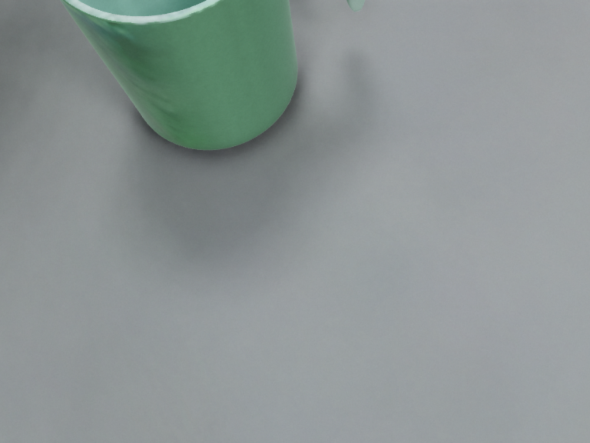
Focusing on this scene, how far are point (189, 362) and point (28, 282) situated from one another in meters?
0.084

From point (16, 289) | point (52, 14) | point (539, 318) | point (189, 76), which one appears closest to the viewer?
point (189, 76)

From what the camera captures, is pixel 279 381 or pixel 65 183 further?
pixel 65 183

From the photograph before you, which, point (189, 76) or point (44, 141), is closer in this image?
point (189, 76)

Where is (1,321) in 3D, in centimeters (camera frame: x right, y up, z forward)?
(-12.9, -4.4, 30.9)

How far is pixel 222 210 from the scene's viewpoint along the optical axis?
317 mm

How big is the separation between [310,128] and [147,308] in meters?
0.111

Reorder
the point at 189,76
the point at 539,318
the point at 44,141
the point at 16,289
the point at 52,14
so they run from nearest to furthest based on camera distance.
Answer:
the point at 189,76 → the point at 539,318 → the point at 16,289 → the point at 44,141 → the point at 52,14

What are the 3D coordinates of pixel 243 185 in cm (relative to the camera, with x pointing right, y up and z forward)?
(-2.3, 1.6, 32.1)

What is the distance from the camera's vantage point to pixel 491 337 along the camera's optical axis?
0.284 m

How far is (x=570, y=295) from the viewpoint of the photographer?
0.941ft

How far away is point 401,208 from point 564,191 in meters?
0.072

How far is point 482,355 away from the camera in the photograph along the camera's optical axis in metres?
0.282

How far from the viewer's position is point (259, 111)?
30.5 centimetres

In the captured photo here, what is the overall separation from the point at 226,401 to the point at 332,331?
0.052 meters

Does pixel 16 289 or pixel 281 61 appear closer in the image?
pixel 281 61

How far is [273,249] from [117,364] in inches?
3.24

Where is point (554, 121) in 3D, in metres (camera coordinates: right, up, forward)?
(0.119, 0.046, 0.316)

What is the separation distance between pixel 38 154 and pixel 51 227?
39mm

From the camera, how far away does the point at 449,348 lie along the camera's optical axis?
285 mm

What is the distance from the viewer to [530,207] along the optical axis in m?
0.303

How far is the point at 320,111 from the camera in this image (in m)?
0.331

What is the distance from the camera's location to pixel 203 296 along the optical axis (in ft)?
0.996
